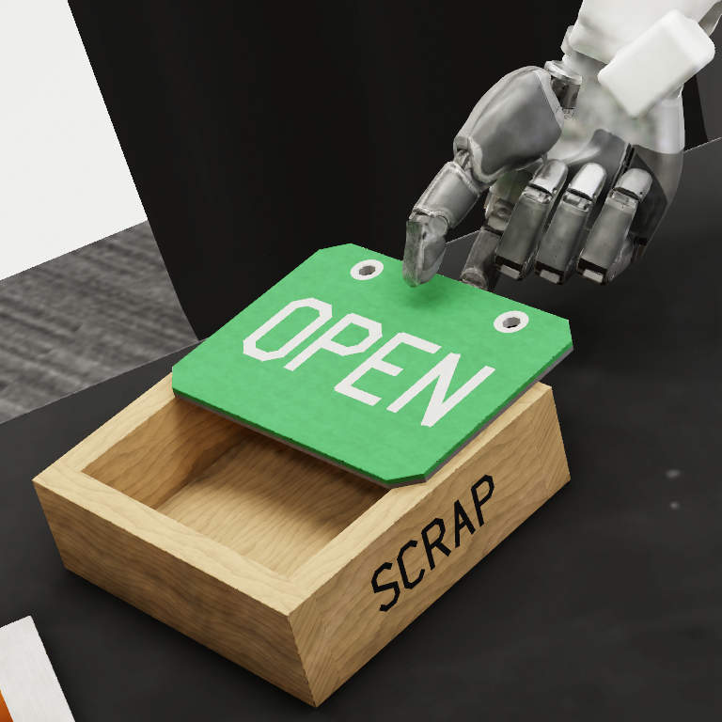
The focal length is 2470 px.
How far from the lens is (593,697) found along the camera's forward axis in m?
1.069

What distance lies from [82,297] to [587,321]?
1.547 m

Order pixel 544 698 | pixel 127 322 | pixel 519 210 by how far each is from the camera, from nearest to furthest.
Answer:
1. pixel 544 698
2. pixel 519 210
3. pixel 127 322

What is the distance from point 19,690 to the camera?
1.130m

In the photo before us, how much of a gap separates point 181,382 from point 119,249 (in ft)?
5.388

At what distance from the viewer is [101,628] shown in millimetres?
1173

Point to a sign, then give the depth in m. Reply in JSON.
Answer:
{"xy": [361, 377], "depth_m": 1.178}

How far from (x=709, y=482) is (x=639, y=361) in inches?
4.10

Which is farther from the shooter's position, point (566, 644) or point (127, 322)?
point (127, 322)

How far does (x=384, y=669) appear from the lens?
1.110 m

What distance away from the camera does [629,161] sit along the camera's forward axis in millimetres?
1233

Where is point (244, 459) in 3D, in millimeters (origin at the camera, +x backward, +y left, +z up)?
(-1239, 58, -49)

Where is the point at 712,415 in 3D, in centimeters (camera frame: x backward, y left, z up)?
(-120.2, -17.1, -2.7)

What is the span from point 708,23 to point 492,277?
0.170 m

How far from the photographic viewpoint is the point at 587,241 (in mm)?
1212

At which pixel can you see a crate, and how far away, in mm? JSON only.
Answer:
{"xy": [230, 530], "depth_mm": 1197}

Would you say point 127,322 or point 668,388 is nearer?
point 668,388

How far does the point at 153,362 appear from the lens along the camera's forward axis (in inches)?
52.62

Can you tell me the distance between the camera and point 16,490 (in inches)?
50.09
